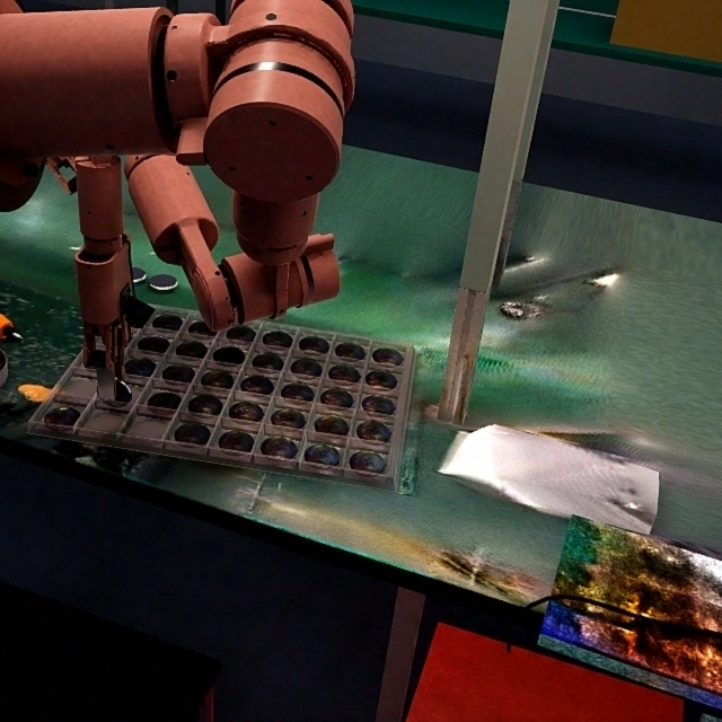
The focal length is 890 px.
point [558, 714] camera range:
112.7 cm.
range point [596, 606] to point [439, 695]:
30.8 cm.
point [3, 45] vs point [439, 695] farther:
Point [439, 695].
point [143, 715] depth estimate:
120.6 cm.
